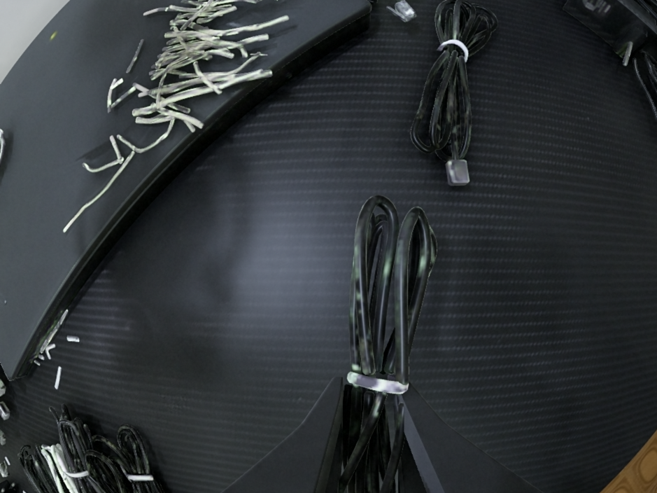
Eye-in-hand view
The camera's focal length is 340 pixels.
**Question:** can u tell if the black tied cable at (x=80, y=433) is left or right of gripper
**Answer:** My answer: left.

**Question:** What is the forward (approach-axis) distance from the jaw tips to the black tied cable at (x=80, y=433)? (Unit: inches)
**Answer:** Something like 0.4 inches.

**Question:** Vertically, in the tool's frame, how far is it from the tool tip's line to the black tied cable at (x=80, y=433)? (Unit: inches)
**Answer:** Estimate: 3.2 inches down.

